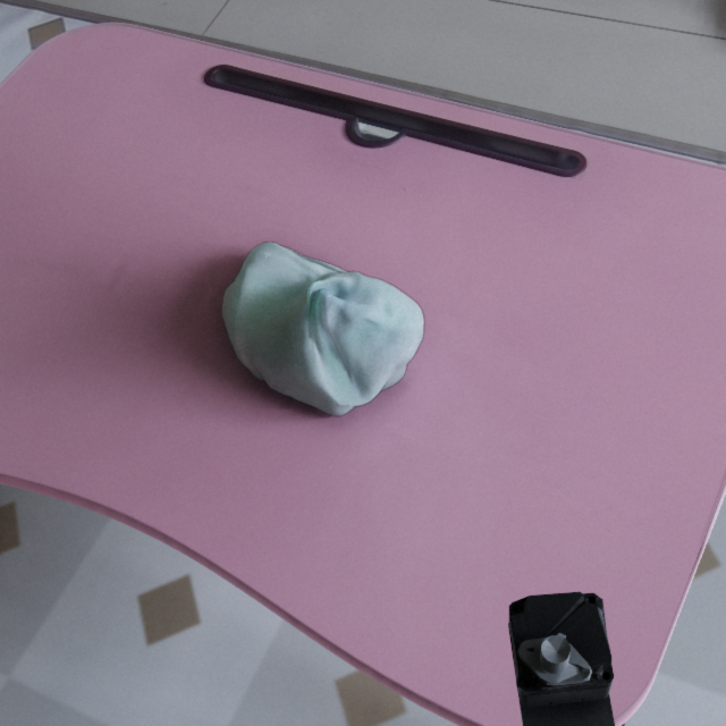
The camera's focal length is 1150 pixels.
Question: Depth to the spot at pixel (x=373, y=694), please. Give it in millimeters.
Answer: 823 millimetres or so.

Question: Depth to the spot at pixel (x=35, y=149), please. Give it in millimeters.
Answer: 826 millimetres or so.

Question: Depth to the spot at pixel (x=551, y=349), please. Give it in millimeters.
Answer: 665 millimetres or so.

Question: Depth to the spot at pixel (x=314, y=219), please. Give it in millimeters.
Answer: 751 millimetres or so.

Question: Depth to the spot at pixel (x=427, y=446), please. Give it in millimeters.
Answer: 636 millimetres or so.

